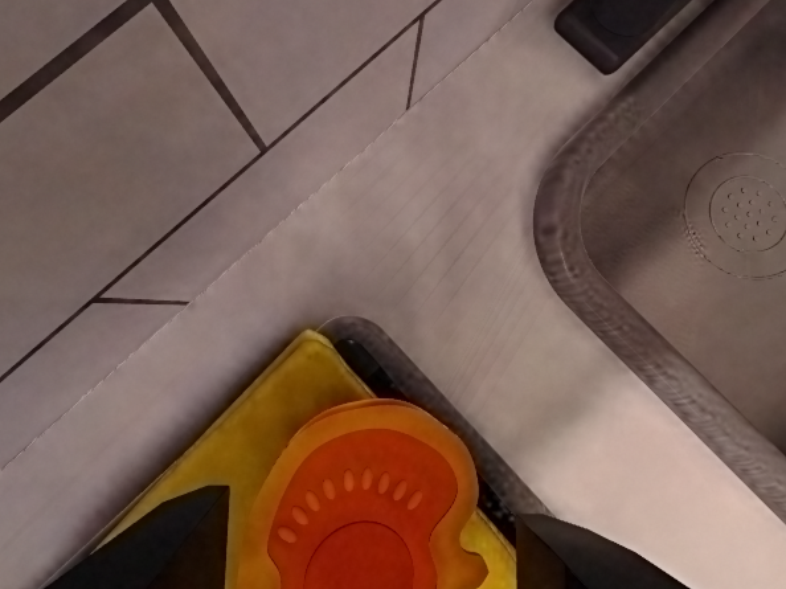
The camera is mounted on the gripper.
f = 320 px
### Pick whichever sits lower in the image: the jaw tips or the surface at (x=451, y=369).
The jaw tips are lower in the image.

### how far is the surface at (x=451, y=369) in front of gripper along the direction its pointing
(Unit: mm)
Roughly 39 mm.

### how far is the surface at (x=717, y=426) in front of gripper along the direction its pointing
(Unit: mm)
Roughly 32 mm.

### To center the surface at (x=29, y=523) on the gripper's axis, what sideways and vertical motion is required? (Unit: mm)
The gripper should go 105 mm to the left and 19 mm down.

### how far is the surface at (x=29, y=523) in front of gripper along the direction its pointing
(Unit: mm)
Roughly 39 mm.

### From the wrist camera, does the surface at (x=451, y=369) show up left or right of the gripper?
I'm going with right.

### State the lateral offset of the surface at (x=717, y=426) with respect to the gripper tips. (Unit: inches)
Around 3.9 in to the right.

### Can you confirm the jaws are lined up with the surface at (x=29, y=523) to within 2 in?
Nope

